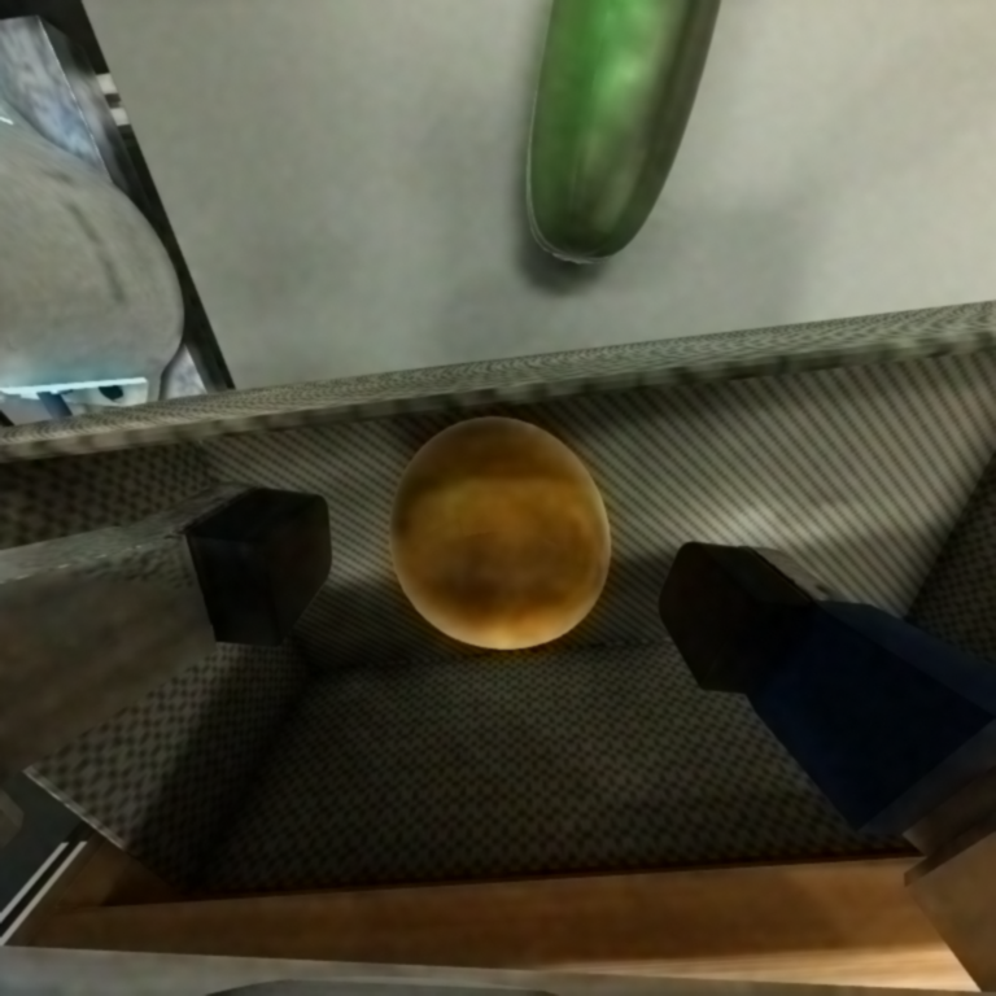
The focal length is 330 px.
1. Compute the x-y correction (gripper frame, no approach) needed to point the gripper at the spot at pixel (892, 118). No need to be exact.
right by 17 centimeters / up by 12 centimeters
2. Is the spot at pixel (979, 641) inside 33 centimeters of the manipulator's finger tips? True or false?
true
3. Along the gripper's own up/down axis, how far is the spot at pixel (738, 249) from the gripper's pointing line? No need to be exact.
up by 8 centimeters
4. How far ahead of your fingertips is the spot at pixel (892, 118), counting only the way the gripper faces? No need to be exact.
15 centimeters
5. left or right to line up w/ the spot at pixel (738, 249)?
right
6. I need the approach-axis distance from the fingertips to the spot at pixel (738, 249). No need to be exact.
15 centimeters
